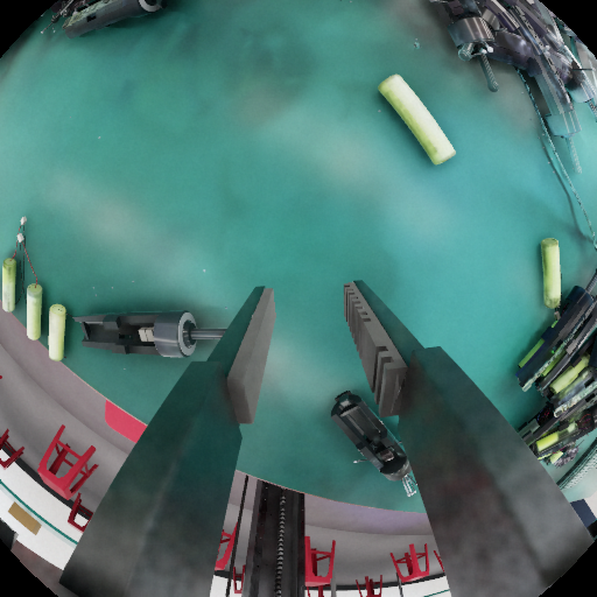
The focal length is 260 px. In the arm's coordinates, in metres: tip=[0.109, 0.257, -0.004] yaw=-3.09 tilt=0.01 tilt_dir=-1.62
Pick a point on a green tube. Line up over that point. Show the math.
Green tube: at (555, 286)
Spot straight below the gripper: (307, 270)
Gap right in the picture ≈ 0.181 m
Gap up in the picture ≈ -0.012 m
Picture right, in the arm's axes = (cos(yaw), sin(yaw)) = (cos(-3.09), sin(-3.09)) = (-0.999, -0.052)
Picture up, in the arm's axes = (-sin(yaw), cos(yaw)) = (0.052, -0.999)
Move = gap right × picture right + gap up × picture up = 0.181 × (-0.999, -0.052) + (-0.012) × (0.052, -0.999) = (-0.181, 0.003) m
New position = tip + move = (0.109, 0.257) + (-0.181, 0.003) = (-0.072, 0.260) m
Length of the move = √((-0.181)² + 0.003²) = 0.181 m
Already lined up (within 0.02 m)? 0.181 ≥ 0.02, so no
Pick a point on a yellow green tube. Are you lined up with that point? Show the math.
Yellow green tube: at (398, 100)
Spot straight below the gripper: (307, 270)
Gap right in the picture ≈ 0.051 m
Gap up in the picture ≈ 0.089 m
Picture right, in the arm's axes = (cos(yaw), sin(yaw)) = (cos(-3.09), sin(-3.09)) = (-0.999, -0.052)
Picture up, in the arm's axes = (-sin(yaw), cos(yaw)) = (0.052, -0.999)
Move = gap right × picture right + gap up × picture up = 0.051 × (-0.999, -0.052) + 0.089 × (0.052, -0.999) = (-0.046, -0.092) m
New position = tip + move = (0.109, 0.257) + (-0.046, -0.092) = (0.063, 0.165) m
Length of the move = √((-0.046)² + (-0.092)²) = 0.103 m
Lined up (within 0.02 m)? 0.103 ≥ 0.02, so no
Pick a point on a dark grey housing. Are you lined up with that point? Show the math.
Dark grey housing: at (144, 325)
Spot straight below the gripper: (307, 270)
Gap right in the picture ≈ -0.098 m
Gap up in the picture ≈ -0.023 m
Picture right, in the arm's axes = (cos(yaw), sin(yaw)) = (cos(-3.09), sin(-3.09)) = (-0.999, -0.052)
Picture up, in the arm's axes = (-sin(yaw), cos(yaw)) = (0.052, -0.999)
Move = gap right × picture right + gap up × picture up = -0.098 × (-0.999, -0.052) + (-0.023) × (0.052, -0.999) = (0.097, 0.028) m
New position = tip + move = (0.109, 0.257) + (0.097, 0.028) = (0.206, 0.285) m
Length of the move = √(0.097² + 0.028²) = 0.101 m
Lined up (within 0.02 m)? 0.101 ≥ 0.02, so no
